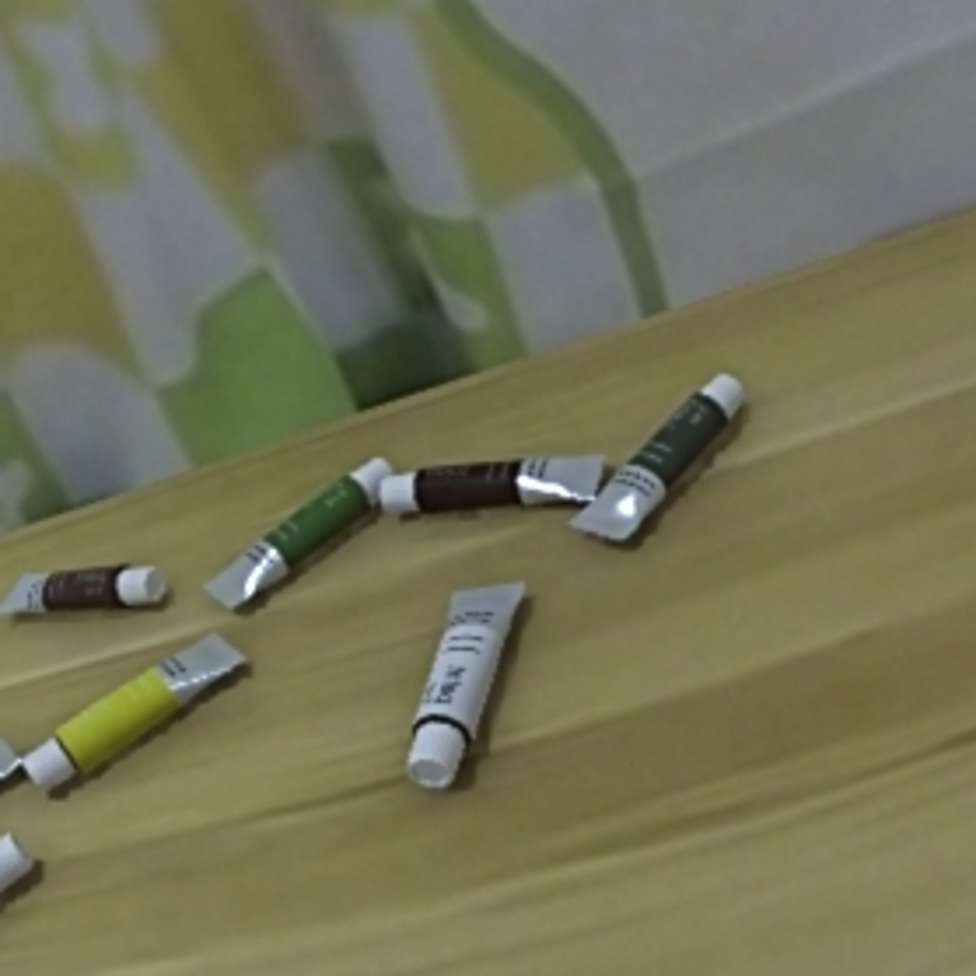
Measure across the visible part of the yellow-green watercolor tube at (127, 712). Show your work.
Physical span ≈ 5.4 cm
Opposite edges: (64, 755), (230, 644)
Span in pixels = √((230 - 64)² + (755 - 644)²) = 200 px
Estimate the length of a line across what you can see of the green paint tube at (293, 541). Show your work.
Physical span ≈ 5.2 cm
Opposite edges: (218, 598), (362, 490)
Span in pixels = √((362 - 218)² + (598 - 490)²) = 180 px
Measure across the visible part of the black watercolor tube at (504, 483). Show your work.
Physical span ≈ 5.3 cm
Opposite edges: (413, 492), (601, 474)
Span in pixels = √((601 - 413)² + (492 - 474)²) = 189 px
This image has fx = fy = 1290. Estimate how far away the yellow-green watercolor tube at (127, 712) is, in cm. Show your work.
Distance from the camera = focal length × physical span / span in pixels = 1290 × 5.4 / 200 = 34.8 cm
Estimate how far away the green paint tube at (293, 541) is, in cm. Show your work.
Distance from the camera = focal length × physical span / span in pixels = 1290 × 5.2 / 180 = 37.3 cm
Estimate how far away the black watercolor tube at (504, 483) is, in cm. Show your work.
Distance from the camera = focal length × physical span / span in pixels = 1290 × 5.3 / 189 = 36.2 cm
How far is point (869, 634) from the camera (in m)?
0.263
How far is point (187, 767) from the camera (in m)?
0.311
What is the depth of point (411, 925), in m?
0.244
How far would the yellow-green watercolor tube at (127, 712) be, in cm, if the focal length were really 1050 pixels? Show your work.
Distance from the camera = focal length × physical span / span in pixels = 1050 × 5.4 / 200 = 28.4 cm
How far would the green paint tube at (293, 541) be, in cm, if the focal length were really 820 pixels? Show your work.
Distance from the camera = focal length × physical span / span in pixels = 820 × 5.2 / 180 = 23.7 cm
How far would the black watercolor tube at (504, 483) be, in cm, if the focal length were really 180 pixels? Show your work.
Distance from the camera = focal length × physical span / span in pixels = 180 × 5.3 / 189 = 5.0 cm
